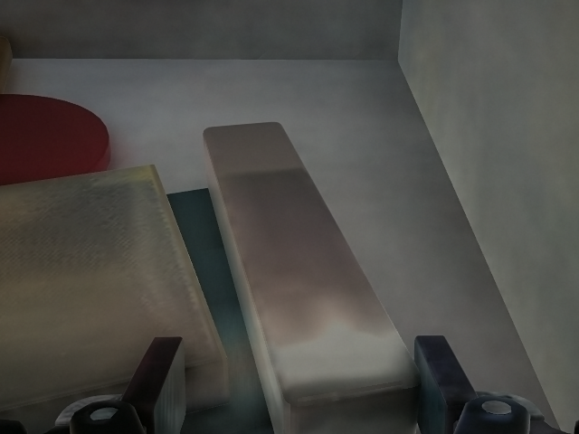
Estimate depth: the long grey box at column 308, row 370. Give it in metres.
0.16 m.
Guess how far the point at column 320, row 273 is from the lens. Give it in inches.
8 in.
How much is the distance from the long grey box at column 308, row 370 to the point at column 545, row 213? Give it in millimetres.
96 mm.
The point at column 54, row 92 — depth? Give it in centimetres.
43 cm.
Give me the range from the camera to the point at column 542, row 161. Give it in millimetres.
208 mm.
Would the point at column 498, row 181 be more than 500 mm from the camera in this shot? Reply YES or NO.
NO.
